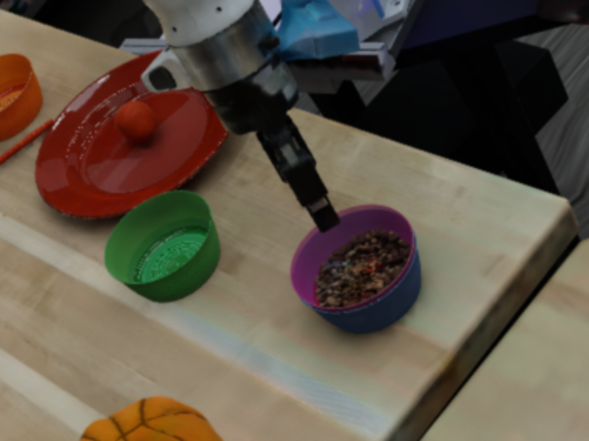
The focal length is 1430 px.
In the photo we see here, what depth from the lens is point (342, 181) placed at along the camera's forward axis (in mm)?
1434

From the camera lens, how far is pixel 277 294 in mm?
1367

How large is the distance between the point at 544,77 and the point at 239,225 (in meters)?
1.053

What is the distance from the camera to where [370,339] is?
50.45 inches

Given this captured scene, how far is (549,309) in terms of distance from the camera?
1221 millimetres

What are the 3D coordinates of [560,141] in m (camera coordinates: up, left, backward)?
(0.151, -0.506, -2.718)

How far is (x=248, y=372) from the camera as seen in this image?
4.316ft

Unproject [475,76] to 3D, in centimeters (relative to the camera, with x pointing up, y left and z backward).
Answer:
(21.9, -27.5, -217.0)

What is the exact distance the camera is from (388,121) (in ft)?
7.863

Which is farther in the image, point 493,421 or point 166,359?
point 166,359

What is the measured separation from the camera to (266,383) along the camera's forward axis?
4.257ft

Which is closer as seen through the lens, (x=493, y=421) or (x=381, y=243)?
(x=493, y=421)

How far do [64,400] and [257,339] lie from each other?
0.207 metres

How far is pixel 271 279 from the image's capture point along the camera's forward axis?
138.4 cm

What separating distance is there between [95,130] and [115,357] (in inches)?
14.02

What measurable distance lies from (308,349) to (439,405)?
13.6 cm
